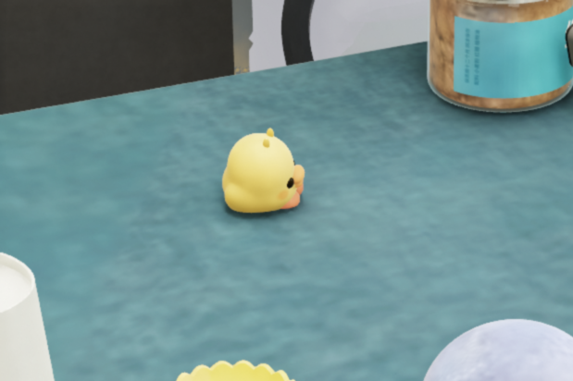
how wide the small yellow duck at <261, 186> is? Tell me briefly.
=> Best guess: 3.2 cm.
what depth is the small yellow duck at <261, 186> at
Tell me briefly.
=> Roughly 101.2 cm.
